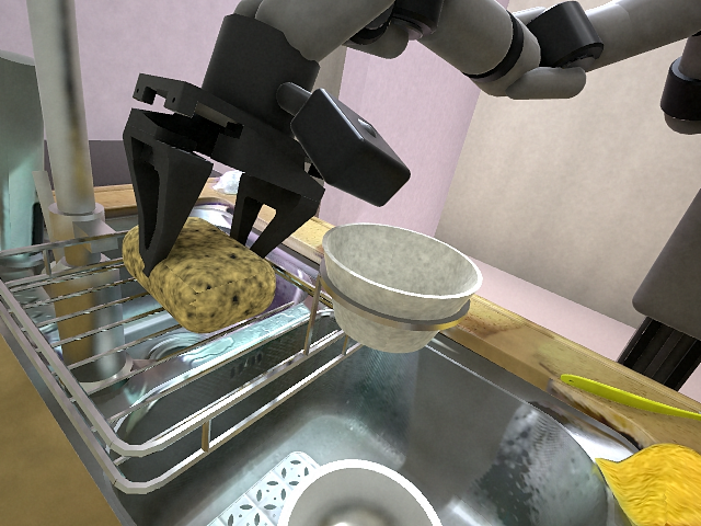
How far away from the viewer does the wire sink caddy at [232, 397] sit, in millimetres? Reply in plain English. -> Roughly 151 mm.
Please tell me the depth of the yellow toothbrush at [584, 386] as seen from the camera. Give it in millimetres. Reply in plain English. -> About 397 mm from the camera.
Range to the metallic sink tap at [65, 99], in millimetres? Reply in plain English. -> Around 225 mm.
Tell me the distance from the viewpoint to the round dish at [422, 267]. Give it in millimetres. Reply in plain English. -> It's about 196 mm away.
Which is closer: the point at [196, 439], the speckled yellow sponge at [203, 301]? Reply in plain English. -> The speckled yellow sponge at [203, 301] is nearer.
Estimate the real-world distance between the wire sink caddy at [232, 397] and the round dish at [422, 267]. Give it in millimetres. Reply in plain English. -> Estimated: 109 mm.
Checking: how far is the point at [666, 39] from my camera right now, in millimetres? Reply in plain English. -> Around 451 mm.
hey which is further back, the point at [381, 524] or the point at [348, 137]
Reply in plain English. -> It would be the point at [381, 524].
